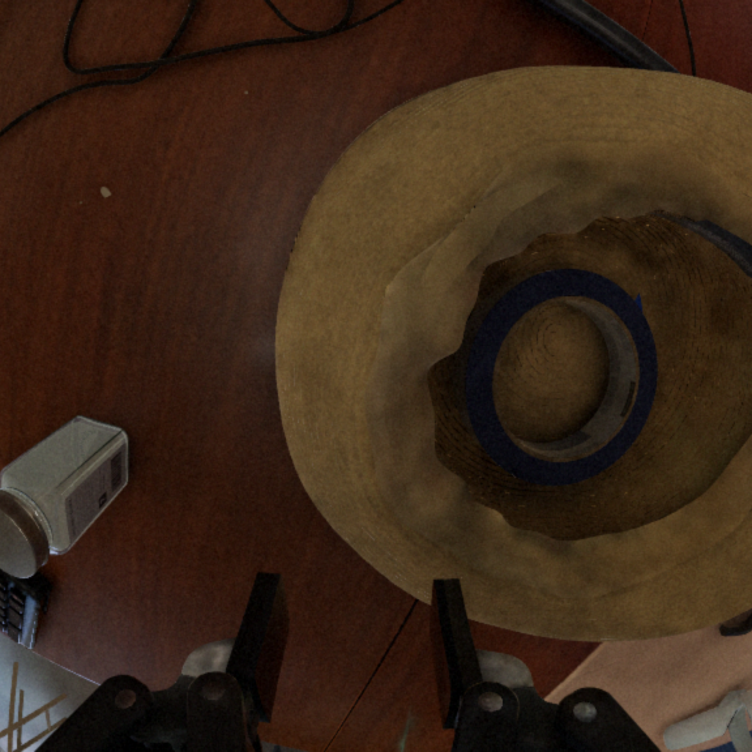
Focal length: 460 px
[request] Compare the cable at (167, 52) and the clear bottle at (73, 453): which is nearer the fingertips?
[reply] the clear bottle
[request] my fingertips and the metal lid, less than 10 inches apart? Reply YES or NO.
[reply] YES
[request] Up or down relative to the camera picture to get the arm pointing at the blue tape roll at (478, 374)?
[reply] up
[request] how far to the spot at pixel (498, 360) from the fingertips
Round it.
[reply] 5 inches
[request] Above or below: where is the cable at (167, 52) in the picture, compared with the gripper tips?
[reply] above
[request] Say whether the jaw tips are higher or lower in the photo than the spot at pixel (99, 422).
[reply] lower
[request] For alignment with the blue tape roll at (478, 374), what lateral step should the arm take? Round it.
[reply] right 2 inches
